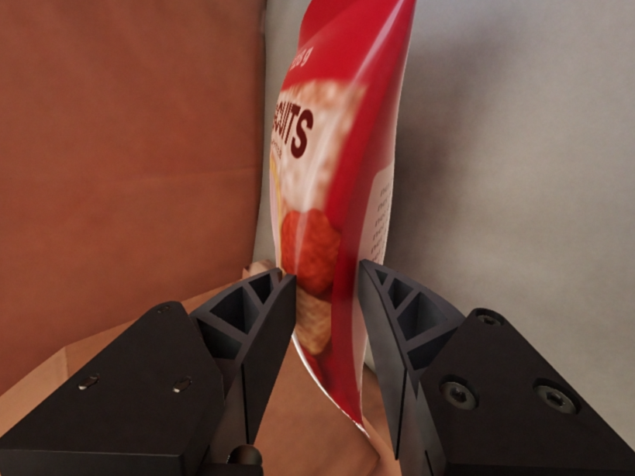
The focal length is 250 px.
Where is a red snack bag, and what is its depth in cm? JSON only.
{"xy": [357, 103], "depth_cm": 8.4}
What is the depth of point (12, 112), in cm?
16.4
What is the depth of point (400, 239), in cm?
17.9
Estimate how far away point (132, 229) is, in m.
0.235
